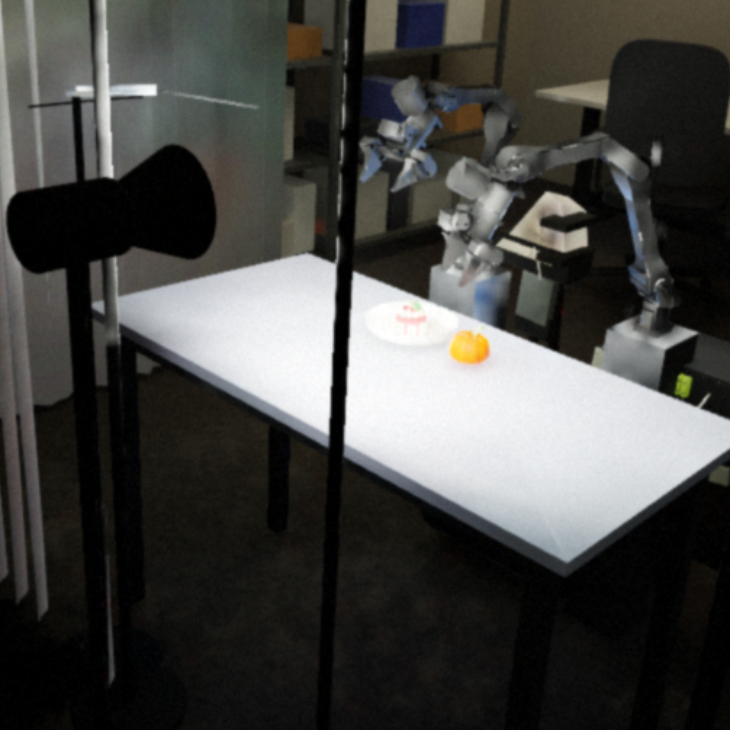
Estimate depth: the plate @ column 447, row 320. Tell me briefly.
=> Roughly 2.22 m from the viewpoint.
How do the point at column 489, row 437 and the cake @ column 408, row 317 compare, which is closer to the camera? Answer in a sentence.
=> Pretty sure it's the point at column 489, row 437.
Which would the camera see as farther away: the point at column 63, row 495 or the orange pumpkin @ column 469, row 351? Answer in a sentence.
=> I think the point at column 63, row 495.
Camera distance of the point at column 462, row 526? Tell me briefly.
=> About 1.66 m.
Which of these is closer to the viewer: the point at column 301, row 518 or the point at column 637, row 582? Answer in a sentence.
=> The nearer one is the point at column 637, row 582.
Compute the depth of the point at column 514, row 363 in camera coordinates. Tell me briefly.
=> About 2.07 m.
